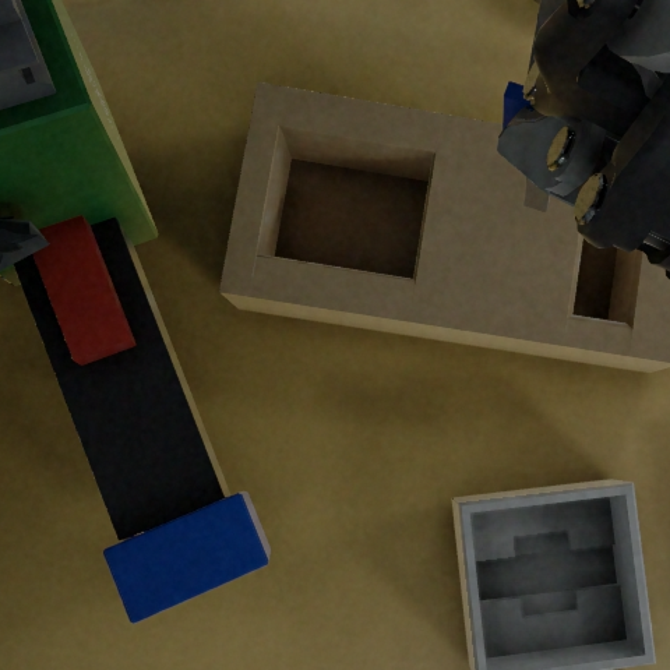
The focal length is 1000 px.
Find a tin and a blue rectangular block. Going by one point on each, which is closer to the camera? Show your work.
Tin: at (547, 596), depth ≈ 34.8 cm
Blue rectangular block: at (224, 535), depth ≈ 28.0 cm
Compare the depths: 28.0 < 34.8
Closer to the camera: blue rectangular block
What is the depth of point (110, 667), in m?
0.340
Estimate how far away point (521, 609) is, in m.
0.347
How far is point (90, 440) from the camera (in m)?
0.283
